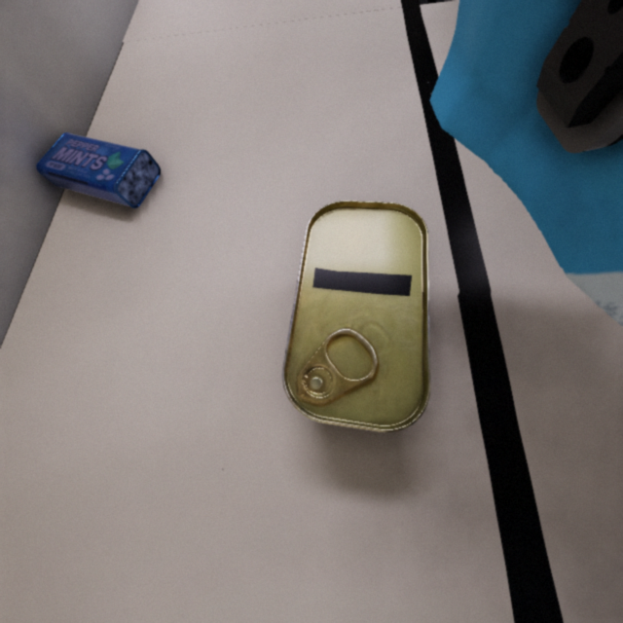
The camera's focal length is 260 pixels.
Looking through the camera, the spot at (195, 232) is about 191 mm away.
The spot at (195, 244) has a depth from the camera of 188 mm.
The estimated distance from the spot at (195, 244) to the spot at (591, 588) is 272 mm.
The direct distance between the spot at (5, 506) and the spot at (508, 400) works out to 277 mm.
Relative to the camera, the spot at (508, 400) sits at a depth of 136 mm.
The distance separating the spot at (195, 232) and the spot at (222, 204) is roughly 29 mm.
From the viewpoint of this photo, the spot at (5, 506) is 143 mm away.
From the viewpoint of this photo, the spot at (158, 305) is 175 mm away.
